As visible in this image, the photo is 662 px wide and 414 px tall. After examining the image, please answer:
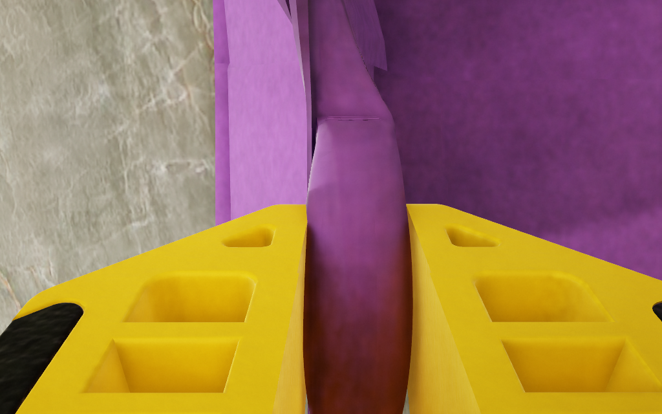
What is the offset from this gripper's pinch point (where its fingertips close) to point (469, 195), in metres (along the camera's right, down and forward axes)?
(0.036, -0.007, 0.118)

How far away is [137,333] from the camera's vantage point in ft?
0.226

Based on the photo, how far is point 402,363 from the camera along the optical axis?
9.1 cm

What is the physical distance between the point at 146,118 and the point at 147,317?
7.66 inches

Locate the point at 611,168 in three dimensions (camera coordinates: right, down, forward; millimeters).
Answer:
(75, -10, 209)

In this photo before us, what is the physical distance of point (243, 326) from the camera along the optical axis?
70 mm

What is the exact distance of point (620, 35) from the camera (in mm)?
205

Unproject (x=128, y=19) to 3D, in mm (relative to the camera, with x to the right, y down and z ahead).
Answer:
(-68, -63, 263)

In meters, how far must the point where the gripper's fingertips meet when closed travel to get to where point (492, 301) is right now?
0.026

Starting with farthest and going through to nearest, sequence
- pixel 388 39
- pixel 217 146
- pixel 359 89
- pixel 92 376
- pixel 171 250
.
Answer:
pixel 217 146
pixel 388 39
pixel 359 89
pixel 171 250
pixel 92 376

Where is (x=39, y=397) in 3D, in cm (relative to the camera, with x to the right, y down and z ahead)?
(-2.2, 1.5, 6.0)

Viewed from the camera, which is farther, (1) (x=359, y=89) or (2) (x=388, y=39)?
(2) (x=388, y=39)

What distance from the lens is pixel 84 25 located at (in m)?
0.269

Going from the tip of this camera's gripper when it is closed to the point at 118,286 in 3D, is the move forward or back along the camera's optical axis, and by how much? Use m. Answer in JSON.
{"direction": "back", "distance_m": 0.027}

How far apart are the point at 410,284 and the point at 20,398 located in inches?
1.82

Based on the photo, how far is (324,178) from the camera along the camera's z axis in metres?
0.093

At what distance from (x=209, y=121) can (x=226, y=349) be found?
0.635ft

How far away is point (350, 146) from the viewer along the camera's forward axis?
0.310 feet

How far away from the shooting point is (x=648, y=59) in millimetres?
203

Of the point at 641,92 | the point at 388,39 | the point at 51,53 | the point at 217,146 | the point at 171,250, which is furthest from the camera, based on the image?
the point at 51,53

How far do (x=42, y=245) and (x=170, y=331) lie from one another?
9.18 inches

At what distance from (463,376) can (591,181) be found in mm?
159

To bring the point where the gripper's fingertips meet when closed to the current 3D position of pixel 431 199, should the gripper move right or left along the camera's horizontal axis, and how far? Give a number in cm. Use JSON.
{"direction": "right", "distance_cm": 2.6}

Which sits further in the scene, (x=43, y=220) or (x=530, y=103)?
(x=43, y=220)

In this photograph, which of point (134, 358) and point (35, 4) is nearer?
point (134, 358)

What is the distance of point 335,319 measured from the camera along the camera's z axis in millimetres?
87
